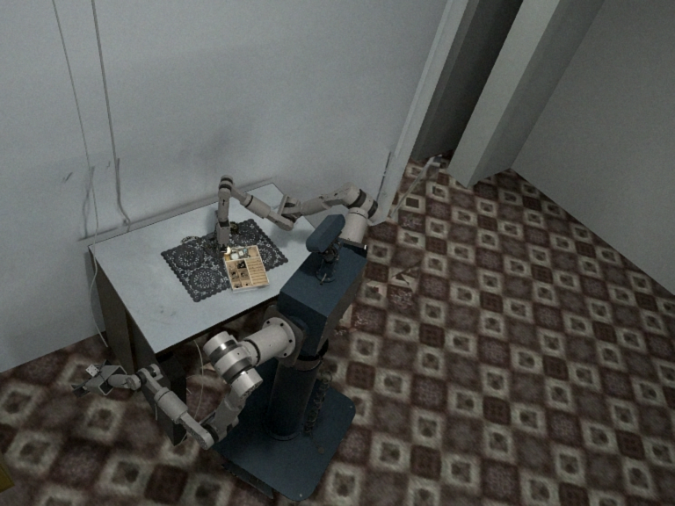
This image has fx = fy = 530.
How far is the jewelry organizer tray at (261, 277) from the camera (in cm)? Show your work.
Actual size ≈ 16.5 cm
Edges: (227, 274), (263, 264)
Size in the image = √((263 − 227)² + (274 − 264)²) = 37 px
Depth = focal length × actual size ÷ size in the image = 530 × 16.5 ÷ 37 = 236.4 cm
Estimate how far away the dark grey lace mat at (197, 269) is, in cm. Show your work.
Actual size ≈ 20.7 cm
Edges: (177, 278), (223, 259)
Size in the image = √((223 − 177)² + (278 − 259)²) = 50 px
Depth = focal length × actual size ÷ size in the image = 530 × 20.7 ÷ 50 = 219.4 cm
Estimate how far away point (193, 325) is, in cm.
201.4
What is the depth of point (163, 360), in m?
2.022
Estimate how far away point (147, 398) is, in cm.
249.9
